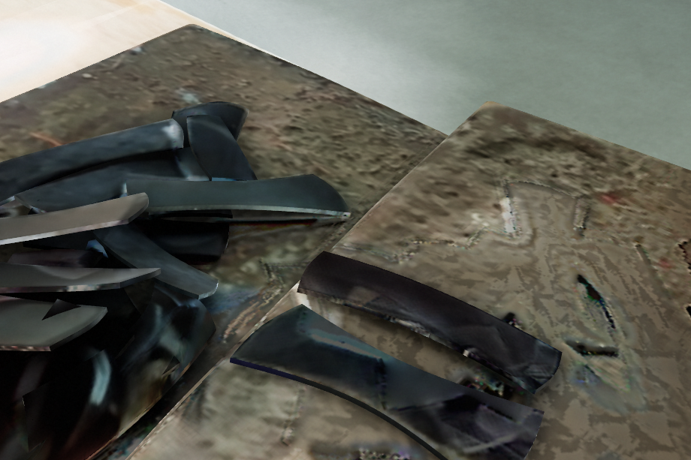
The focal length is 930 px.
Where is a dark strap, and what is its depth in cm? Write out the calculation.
Position in the image: (400, 392)
Edge pixels: (265, 322), (524, 459)
Apparent span = √((524 - 265)² + (459 - 322)²) = 293 px
Physical span ≈ 5.9 cm
Distance = focal length × physical span / apparent span = 930 × 5.9 / 293 = 18.7 cm
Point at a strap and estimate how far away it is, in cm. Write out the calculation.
Position in the image: (257, 193)
Edge pixels: (126, 190), (340, 195)
Apparent span = √((340 - 126)² + (195 - 190)²) = 214 px
Physical span ≈ 6.0 cm
Distance = focal length × physical span / apparent span = 930 × 6.0 / 214 = 26.1 cm
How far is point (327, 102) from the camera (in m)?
0.31
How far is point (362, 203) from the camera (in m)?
0.26
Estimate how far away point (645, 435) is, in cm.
18.1
